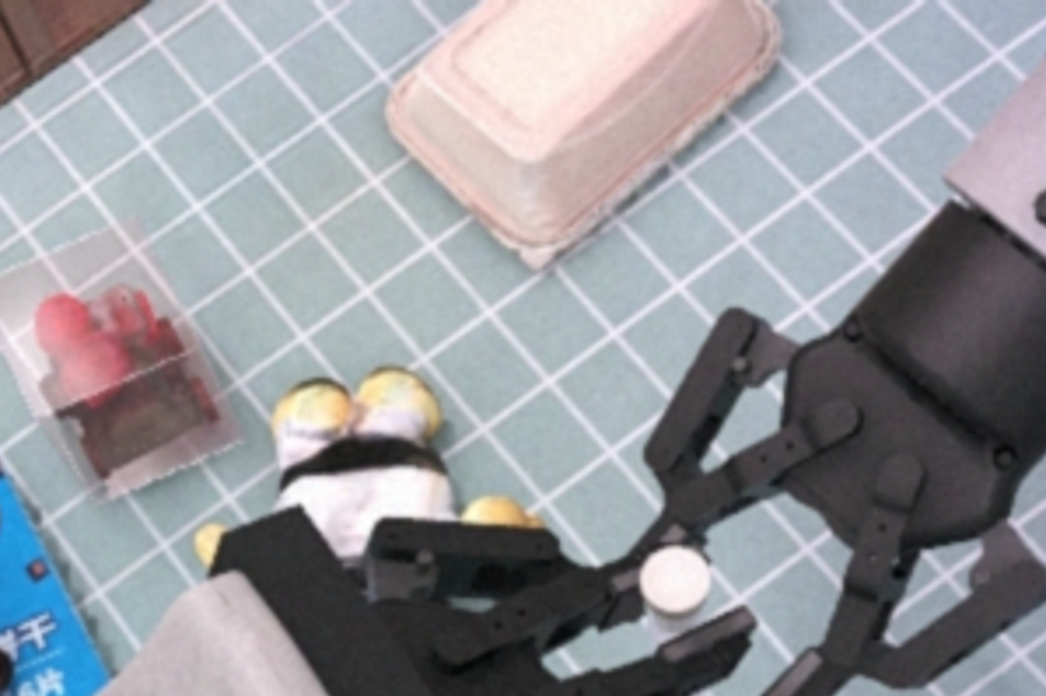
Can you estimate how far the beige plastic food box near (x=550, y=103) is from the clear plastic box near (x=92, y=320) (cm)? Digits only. 24.6
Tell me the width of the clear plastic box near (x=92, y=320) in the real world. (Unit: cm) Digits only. 8.3
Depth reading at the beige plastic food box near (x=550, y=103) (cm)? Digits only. 104.6
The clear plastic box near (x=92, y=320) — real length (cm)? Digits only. 12.5
